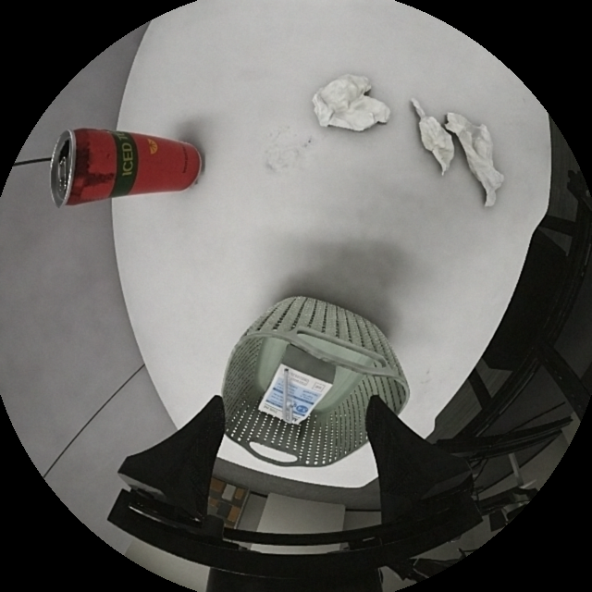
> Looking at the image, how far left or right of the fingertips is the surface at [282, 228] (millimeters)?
12 millimeters left
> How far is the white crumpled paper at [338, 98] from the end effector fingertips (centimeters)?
~23.4 centimeters
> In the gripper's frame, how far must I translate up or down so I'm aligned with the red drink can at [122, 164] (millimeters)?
159 millimeters up
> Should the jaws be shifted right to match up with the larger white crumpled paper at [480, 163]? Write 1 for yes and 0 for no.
1
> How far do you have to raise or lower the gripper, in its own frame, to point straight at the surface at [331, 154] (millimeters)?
172 millimeters up
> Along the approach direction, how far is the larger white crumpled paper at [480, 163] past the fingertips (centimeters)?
~5.8 centimeters
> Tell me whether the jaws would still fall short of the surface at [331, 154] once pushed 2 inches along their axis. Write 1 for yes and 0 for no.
1
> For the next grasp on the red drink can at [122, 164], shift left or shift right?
left
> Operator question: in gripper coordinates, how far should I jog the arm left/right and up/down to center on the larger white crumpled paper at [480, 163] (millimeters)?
168 millimeters right, 180 millimeters up
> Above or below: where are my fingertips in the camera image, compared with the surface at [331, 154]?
below
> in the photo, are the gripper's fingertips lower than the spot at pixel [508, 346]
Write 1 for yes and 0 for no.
1
